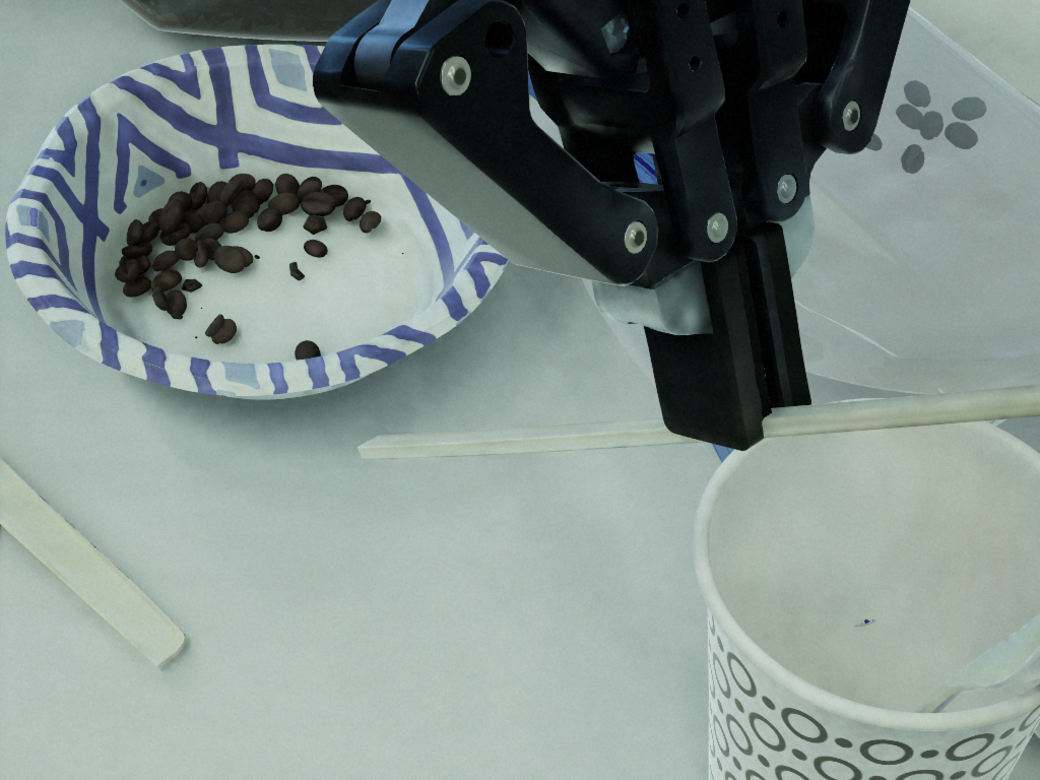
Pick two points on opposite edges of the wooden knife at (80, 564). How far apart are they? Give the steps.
Actual span ≈ 1.3 cm
Opposite edges: (64, 582), (96, 547)
Span in pixels = √((96 − 64)² + (582 − 547)²) = 47 px
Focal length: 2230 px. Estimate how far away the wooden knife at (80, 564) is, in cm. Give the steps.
Distance = focal length × actual span ÷ span in pixels = 2230 × 1.3 ÷ 47 = 61.7 cm
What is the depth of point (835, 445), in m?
0.509
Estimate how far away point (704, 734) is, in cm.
58.0
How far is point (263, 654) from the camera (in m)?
0.593
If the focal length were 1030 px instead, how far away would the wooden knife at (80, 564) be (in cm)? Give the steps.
Distance = focal length × actual span ÷ span in pixels = 1030 × 1.3 ÷ 47 = 28.5 cm
